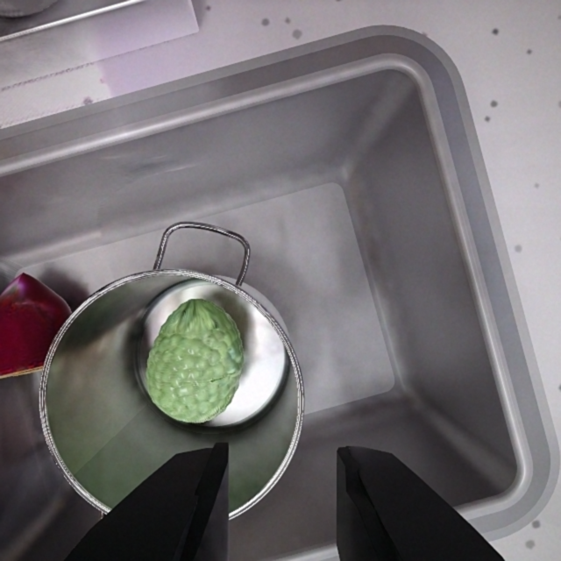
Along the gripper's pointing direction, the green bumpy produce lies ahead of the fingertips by 6 cm.
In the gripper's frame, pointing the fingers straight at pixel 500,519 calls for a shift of 8 cm to the right and 4 cm down.
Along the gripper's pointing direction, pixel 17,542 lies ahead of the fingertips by 7 cm.
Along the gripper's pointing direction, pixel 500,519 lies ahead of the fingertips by 4 cm.
